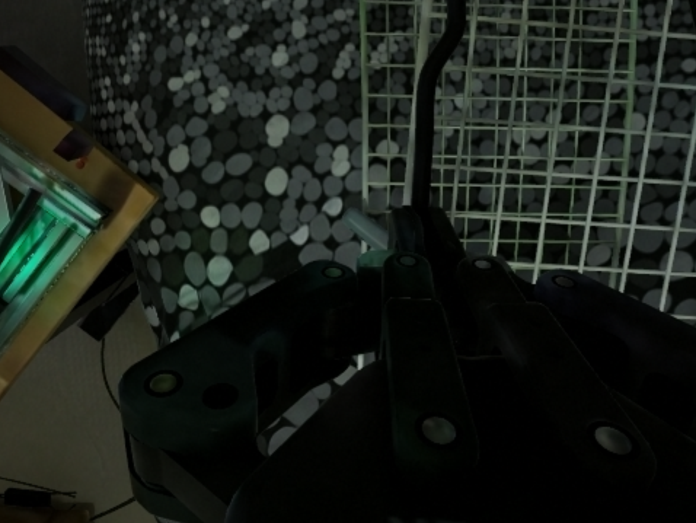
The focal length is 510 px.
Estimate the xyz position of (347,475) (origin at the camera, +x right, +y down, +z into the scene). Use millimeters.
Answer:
(0, 30, 75)

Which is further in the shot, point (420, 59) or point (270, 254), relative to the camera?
point (270, 254)

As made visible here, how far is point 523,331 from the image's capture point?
0.096m

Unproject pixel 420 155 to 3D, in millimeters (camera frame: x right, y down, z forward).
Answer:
(23, -34, 162)

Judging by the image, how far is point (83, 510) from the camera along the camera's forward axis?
5.148 feet

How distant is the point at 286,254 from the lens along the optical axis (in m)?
0.654

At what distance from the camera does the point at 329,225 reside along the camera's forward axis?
0.640 m

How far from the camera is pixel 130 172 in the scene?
663 millimetres

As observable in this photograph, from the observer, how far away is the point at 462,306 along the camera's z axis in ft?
0.421

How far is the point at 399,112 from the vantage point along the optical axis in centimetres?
61.8

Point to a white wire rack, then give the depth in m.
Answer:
(475, 5), 0.268 m

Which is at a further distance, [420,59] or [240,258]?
[240,258]

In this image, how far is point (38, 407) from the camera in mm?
1556

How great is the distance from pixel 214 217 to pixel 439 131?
0.310 meters

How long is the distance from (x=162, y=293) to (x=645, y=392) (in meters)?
0.722

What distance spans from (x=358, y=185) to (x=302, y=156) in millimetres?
82

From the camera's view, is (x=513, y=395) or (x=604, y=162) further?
(x=604, y=162)

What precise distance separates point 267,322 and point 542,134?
0.627 m
